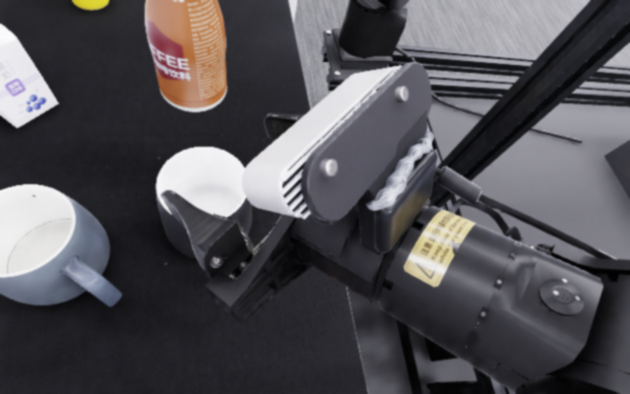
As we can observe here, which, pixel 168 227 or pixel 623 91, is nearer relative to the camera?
pixel 168 227

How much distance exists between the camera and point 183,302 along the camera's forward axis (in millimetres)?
356

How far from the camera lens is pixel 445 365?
873 millimetres

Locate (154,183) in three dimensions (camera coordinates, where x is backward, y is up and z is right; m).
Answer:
(-0.410, 0.015, -0.187)

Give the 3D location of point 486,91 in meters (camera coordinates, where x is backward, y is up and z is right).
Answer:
(-0.688, 0.207, 0.336)

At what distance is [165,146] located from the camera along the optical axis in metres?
0.436

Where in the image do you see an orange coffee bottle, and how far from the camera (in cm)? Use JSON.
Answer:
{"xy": [188, 69], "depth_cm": 27.1}

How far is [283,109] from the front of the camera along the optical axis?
0.502 m

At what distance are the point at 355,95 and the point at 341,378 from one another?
0.314m

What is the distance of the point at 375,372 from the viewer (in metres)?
0.884

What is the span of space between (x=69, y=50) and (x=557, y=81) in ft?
1.875

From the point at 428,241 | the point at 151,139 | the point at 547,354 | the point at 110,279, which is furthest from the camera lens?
the point at 151,139

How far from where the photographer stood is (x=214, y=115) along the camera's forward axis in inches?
18.60

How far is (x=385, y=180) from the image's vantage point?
13.0 cm

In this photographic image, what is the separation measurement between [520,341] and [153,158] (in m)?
0.414

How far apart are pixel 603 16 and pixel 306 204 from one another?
28.8cm

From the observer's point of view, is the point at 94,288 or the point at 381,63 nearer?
the point at 94,288

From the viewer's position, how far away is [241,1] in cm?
59.6

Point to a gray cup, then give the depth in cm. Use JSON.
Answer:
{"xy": [47, 264], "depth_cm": 27.0}
